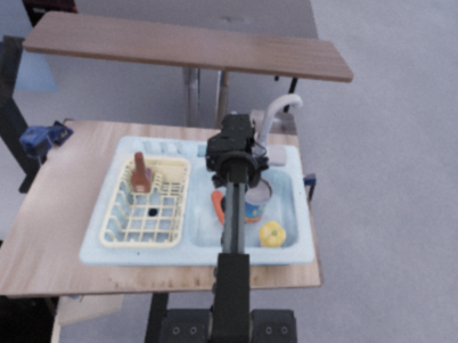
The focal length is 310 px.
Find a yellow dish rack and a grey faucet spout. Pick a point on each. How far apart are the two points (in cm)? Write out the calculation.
Yellow dish rack: pixel (170, 174), depth: about 64.5 cm
Grey faucet spout: pixel (295, 98), depth: about 61.8 cm
Offset across the image: about 29.8 cm
Depth offset = 64.5 - 61.8 = 2.7 cm
Straight-line distance = sqrt(offset across the image^2 + depth offset^2) = sqrt(29.8^2 + 2.7^2) = 29.9 cm
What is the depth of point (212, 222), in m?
0.637
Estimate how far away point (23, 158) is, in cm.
128.8
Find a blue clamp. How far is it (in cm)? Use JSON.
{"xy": [58, 135], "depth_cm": 69.9}
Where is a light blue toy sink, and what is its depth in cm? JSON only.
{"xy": [199, 223], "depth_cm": 63.1}
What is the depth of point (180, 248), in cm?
53.8
